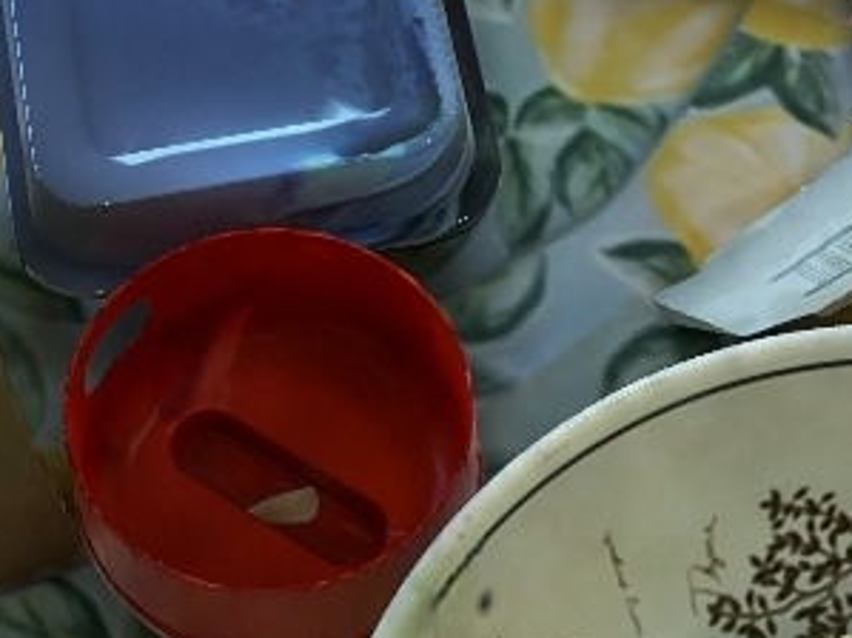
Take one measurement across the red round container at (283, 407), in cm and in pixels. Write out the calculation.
Real span ≈ 12.8 cm
Edge pixels: (135, 615), (387, 262)
Span in pixels = sqrt((387 - 135)^2 + (615 - 262)^2) = 434 px
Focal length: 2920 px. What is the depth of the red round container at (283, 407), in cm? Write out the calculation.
Depth = focal length * real span / span in pixels = 2920 * 12.8 / 434 = 86.1 cm
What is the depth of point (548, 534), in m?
0.831
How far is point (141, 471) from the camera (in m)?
0.897
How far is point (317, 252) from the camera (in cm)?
87.5
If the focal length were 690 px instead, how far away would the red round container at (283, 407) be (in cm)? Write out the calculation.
Depth = focal length * real span / span in pixels = 690 * 12.8 / 434 = 20.4 cm
